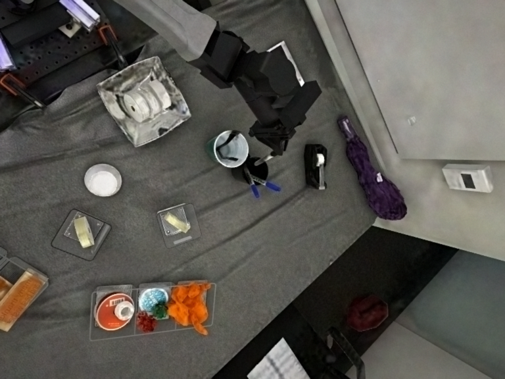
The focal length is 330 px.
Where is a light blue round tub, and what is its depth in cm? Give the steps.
Position in the image: (148, 297)
Edges: (138, 302), (168, 300)
Size in the image = sqrt((168 - 138)^2 + (302 - 300)^2) = 30 px
True size ≈ 8.1 cm
Depth = focal length * true size / size in the image = 330 * 8.1 / 30 = 89.1 cm
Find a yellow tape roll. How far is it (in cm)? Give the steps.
Position in the image: (85, 229)
Edges: (79, 218), (88, 246)
Size in the image = sqrt((88 - 79)^2 + (246 - 218)^2) = 29 px
True size ≈ 7.3 cm
Depth = focal length * true size / size in the image = 330 * 7.3 / 29 = 83.1 cm
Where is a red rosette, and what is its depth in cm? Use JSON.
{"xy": [146, 323], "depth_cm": 89.0}
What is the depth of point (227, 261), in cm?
104.0
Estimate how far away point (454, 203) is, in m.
1.082
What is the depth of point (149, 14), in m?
0.461
